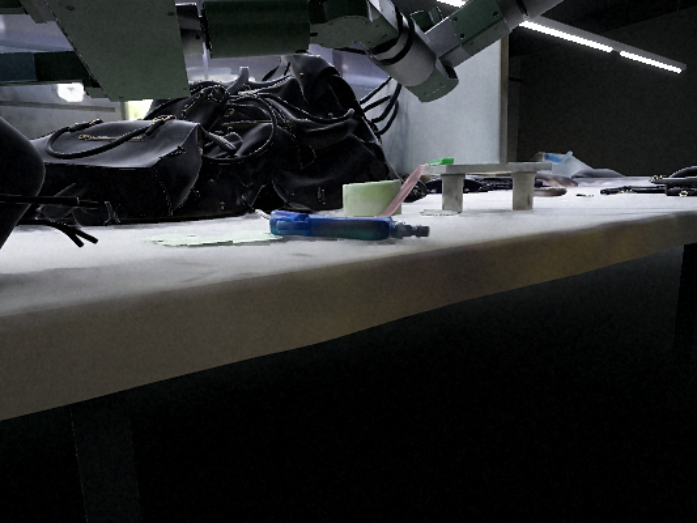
From the camera, how far is the blue air blow gun at pixel (306, 225)? -> 46.0 cm
I want to know how far the pink ribbon strip at pixel (402, 194) is from the camera. -> 75.4 cm
How far is point (681, 493) beyond the black handbag at pixel (171, 148) as seen from the camera? -> 40.4 cm
